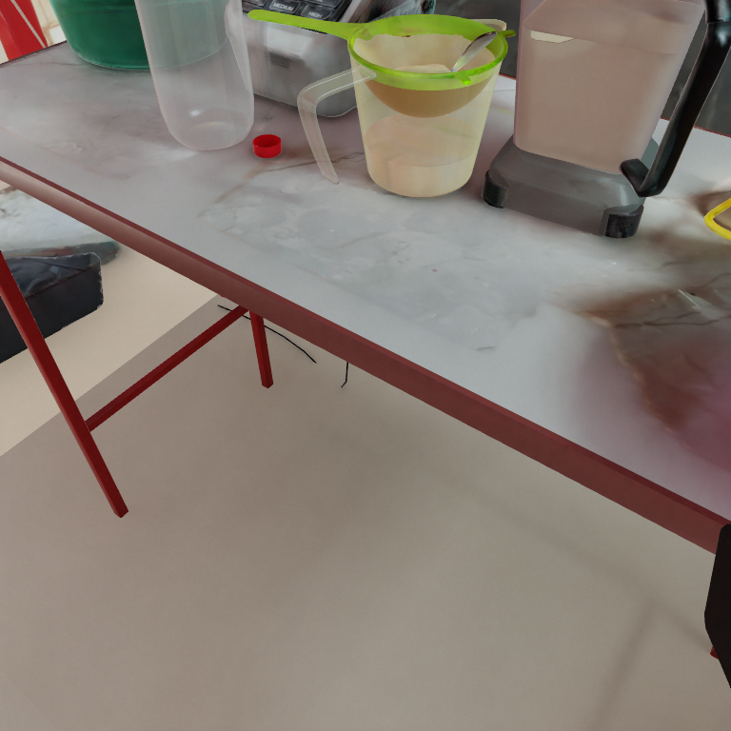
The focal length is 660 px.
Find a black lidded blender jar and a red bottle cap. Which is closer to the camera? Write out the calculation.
Black lidded blender jar: pixel (615, 103), depth ≈ 53.7 cm
Red bottle cap: pixel (266, 143), depth ≈ 72.7 cm
Comparison: 53.7 < 72.7
Closer to the camera: black lidded blender jar
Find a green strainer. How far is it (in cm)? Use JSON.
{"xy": [433, 37], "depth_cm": 65.0}
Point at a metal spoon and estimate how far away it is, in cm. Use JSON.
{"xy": [483, 39], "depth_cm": 49.1}
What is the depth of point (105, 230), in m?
0.659
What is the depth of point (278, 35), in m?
0.730
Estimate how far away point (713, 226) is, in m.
0.549
